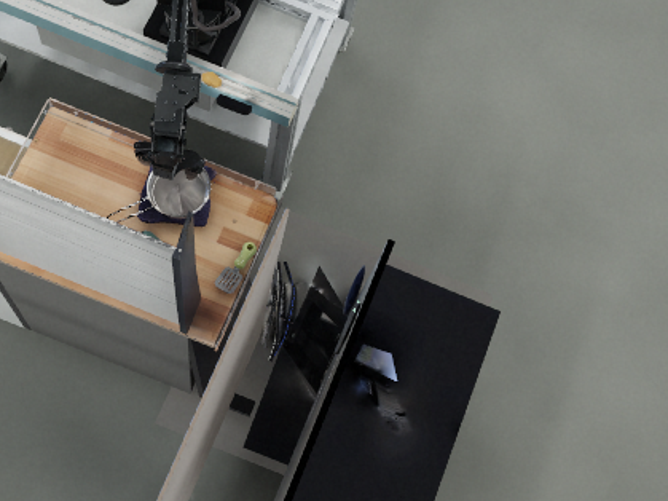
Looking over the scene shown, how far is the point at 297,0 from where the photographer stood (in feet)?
6.267

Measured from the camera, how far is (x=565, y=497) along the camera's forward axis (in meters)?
2.226

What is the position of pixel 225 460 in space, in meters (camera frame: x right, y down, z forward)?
(-0.210, 0.409, 2.176)

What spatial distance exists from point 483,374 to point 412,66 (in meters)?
0.712

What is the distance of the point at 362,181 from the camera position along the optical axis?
238.1cm

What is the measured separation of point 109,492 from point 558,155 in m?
1.191

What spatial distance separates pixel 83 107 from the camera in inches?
92.88

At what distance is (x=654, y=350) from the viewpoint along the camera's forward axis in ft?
7.680

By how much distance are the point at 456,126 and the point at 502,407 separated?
24.82 inches

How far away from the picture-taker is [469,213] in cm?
238.7

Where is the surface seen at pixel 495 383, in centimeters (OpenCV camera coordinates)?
(33.5, 27.7, 228.0)

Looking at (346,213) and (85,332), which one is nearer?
(85,332)

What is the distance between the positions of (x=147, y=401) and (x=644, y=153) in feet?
4.016

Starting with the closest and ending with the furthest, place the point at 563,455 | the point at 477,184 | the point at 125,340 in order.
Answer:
the point at 125,340 < the point at 563,455 < the point at 477,184

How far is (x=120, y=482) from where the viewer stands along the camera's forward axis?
7.031 feet

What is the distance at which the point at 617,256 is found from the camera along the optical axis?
2396mm

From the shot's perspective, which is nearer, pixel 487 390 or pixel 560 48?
pixel 487 390

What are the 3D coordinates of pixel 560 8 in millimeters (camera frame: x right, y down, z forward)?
(533, -569, 2565)

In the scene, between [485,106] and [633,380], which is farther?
[485,106]

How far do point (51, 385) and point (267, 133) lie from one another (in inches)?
25.30

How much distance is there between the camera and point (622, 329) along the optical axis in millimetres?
2347

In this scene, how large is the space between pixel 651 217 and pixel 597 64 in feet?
1.266

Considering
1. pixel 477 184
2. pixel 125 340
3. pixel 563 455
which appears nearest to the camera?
pixel 125 340
